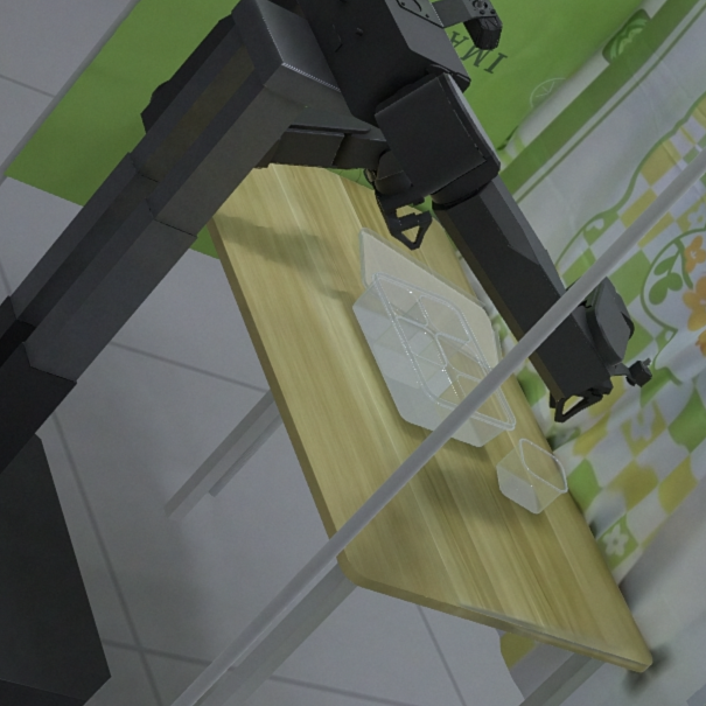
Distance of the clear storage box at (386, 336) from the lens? Approx. 366 centimeters.
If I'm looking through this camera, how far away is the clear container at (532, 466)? Approx. 370 centimeters.
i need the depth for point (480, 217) Approx. 307 centimeters.
